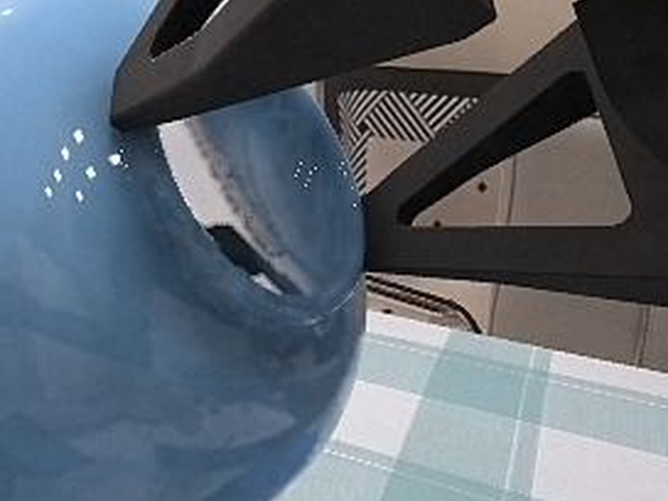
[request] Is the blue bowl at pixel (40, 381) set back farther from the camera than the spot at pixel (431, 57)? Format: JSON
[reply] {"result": false}
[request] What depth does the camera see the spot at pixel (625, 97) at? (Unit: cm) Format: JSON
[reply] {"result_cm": 10}
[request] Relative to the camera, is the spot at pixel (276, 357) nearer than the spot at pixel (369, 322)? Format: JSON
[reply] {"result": true}
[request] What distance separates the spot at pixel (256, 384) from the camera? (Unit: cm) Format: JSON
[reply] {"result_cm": 15}
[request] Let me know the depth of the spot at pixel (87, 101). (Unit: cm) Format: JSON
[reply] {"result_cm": 14}
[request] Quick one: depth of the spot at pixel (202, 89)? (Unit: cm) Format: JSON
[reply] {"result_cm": 12}
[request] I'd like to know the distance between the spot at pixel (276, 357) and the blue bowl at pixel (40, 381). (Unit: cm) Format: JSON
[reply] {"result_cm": 5}
